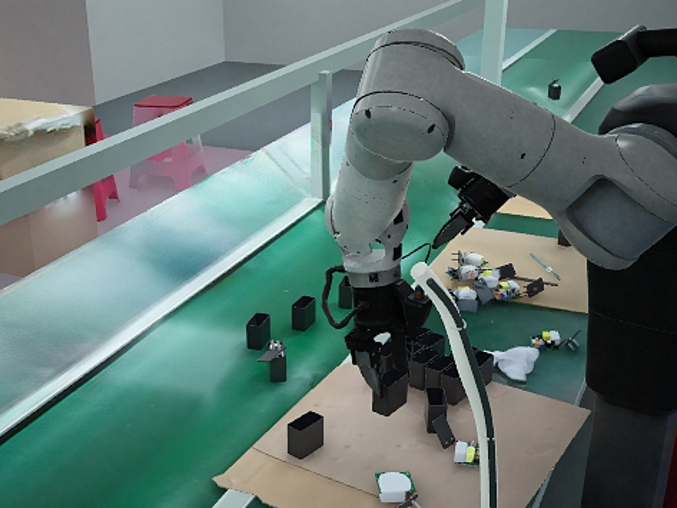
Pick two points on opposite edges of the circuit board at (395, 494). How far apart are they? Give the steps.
Physical size ≈ 4.9 cm
Edges: (380, 499), (414, 488)
Size in pixels = √((414 − 380)² + (499 − 488)²) = 36 px
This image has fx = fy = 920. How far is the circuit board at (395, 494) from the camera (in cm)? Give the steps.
Distance from the camera = focal length × physical size ÷ size in pixels = 920 × 4.9 ÷ 36 = 125.2 cm
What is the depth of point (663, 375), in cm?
120.1
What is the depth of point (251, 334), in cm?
167.8
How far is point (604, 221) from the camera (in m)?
0.994
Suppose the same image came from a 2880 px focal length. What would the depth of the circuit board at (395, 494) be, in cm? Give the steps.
Distance from the camera = focal length × physical size ÷ size in pixels = 2880 × 4.9 ÷ 36 = 392.0 cm
